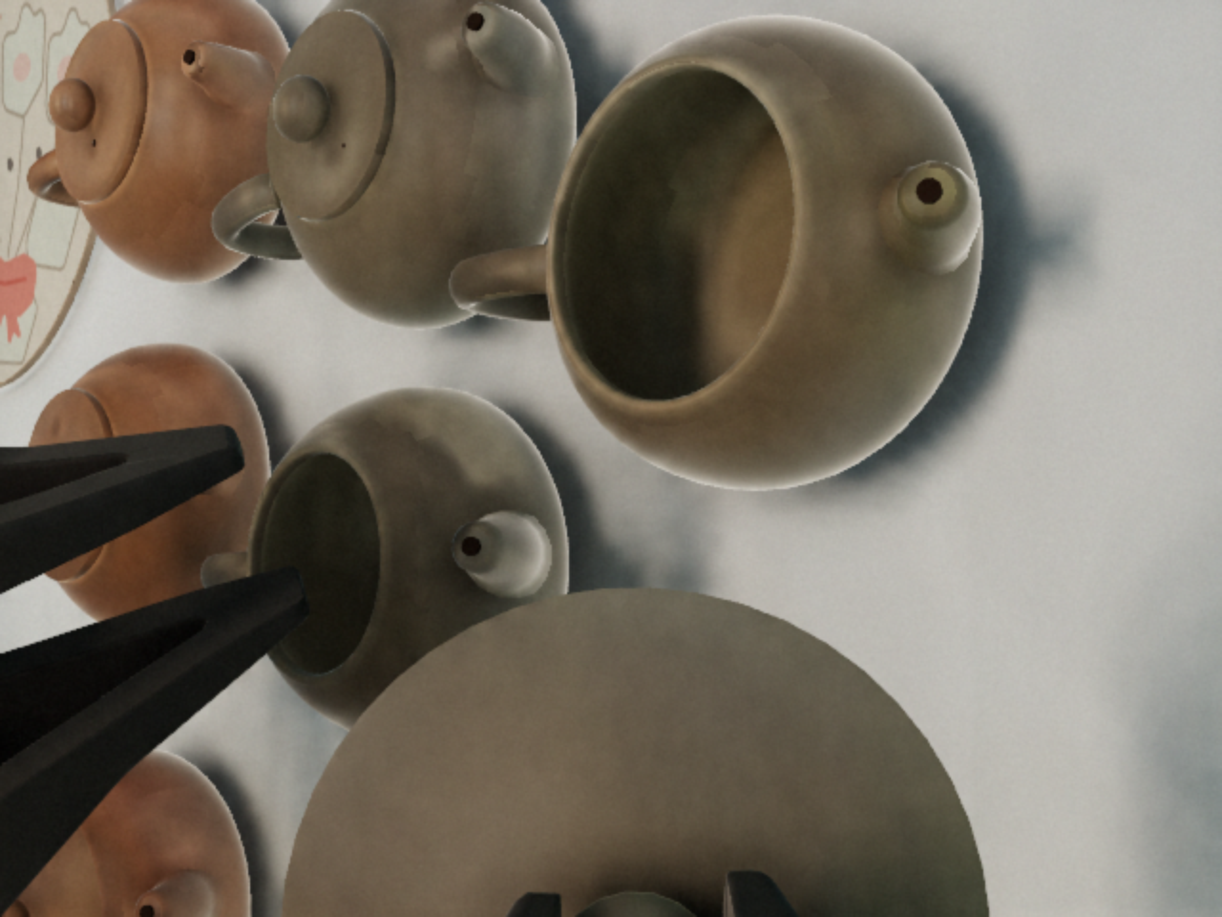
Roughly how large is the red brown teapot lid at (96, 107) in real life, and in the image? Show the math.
Physical size ~ 4.8 cm
Opposite edges: (89, 204), (103, 21)
Size in the image = sqrt((103 - 89)**2 + (204 - 21)**2) = 184 px
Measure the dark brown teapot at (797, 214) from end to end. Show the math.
Physical size ~ 7.6 cm
Opposite edges: (607, 430), (920, 76)
Size in the image = sqrt((920 - 607)**2 + (430 - 76)**2) = 473 px
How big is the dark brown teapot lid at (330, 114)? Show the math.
Physical size ~ 4.4 cm
Opposite edges: (313, 221), (348, 9)
Size in the image = sqrt((348 - 313)**2 + (221 - 9)**2) = 215 px
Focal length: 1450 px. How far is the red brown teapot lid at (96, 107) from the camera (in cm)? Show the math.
Distance = focal length * physical size / size in the image = 1450 * 4.8 / 184 = 37.8 cm
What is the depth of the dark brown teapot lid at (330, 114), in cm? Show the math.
Distance = focal length * physical size / size in the image = 1450 * 4.4 / 215 = 29.7 cm
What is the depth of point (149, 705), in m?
0.20
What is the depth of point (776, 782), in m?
0.12
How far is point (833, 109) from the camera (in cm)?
21.8
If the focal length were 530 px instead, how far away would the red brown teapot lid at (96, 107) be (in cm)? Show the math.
Distance = focal length * physical size / size in the image = 530 * 4.8 / 184 = 13.8 cm
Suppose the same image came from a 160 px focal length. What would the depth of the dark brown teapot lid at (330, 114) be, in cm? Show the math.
Distance = focal length * physical size / size in the image = 160 * 4.4 / 215 = 3.3 cm
